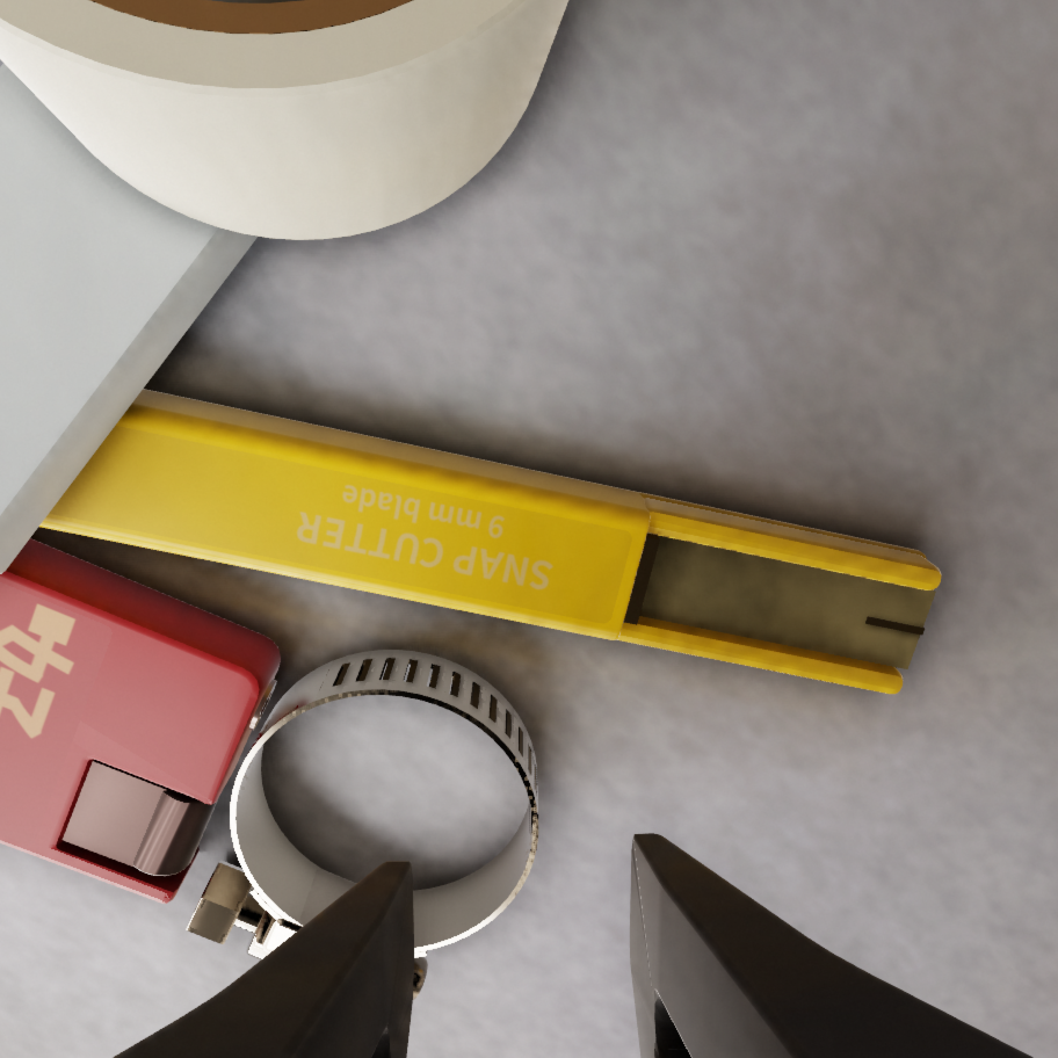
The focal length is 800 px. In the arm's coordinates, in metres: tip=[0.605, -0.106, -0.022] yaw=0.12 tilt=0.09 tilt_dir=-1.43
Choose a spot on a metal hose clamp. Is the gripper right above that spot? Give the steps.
Metal hose clamp: at (443, 922)
Going straight down, the gripper lands at: (521, 782)
Offset right in the picture ≈ -0.009 m
Offset up in the picture ≈ -0.015 m
Picture right, in the arm's axes = (cos(yaw), sin(yaw)) = (cos(0.12), sin(0.12)) = (0.993, 0.120)
Picture up, in the arm's axes = (-sin(yaw), cos(yaw)) = (-0.120, 0.993)
Move = offset right × picture right + offset up × picture up = -0.009 × (0.993, 0.120) + (-0.015) × (-0.120, 0.993) = (-0.007, -0.016) m
Goal = tip + move = (0.605, -0.106) + (-0.007, -0.016) = (0.598, -0.122) m
Distance to move = √((-0.007)² + (-0.016)²) = 0.017 m
Lined up (within 0.02 m)? 0.017 < 0.02, so yes
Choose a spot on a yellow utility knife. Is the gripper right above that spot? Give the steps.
Yellow utility knife: at (464, 526)
Going straight down, the gripper lands at: (521, 782)
Offset right in the picture ≈ -0.006 m
Offset up in the picture ≈ 0.037 m
Picture right, in the arm's axes = (cos(yaw), sin(yaw)) = (cos(0.12), sin(0.12)) = (0.993, 0.120)
Picture up, in the arm's axes = (-sin(yaw), cos(yaw)) = (-0.120, 0.993)
Move = offset right × picture right + offset up × picture up = -0.006 × (0.993, 0.120) + 0.037 × (-0.120, 0.993) = (-0.010, 0.036) m
Goal = tip + move = (0.605, -0.106) + (-0.010, 0.036) = (0.595, -0.070) m
Distance to move = √((-0.010)² + 0.036²) = 0.037 m
Lined up (within 0.02 m)? 0.037 ≥ 0.02, so no
